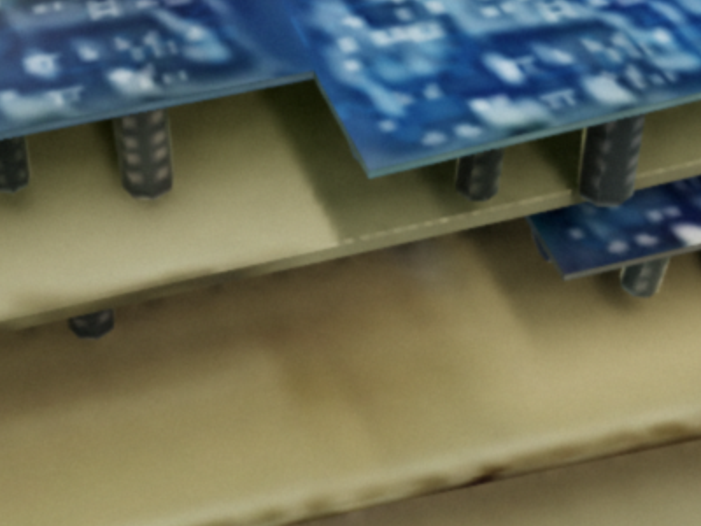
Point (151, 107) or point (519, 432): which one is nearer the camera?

Point (151, 107)

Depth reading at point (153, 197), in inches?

5.7 in

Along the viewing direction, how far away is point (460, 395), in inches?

6.3 in

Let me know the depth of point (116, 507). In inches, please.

5.7 in

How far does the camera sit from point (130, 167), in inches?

5.5 in

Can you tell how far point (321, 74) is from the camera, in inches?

5.3 in

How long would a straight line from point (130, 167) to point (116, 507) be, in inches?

1.6 in

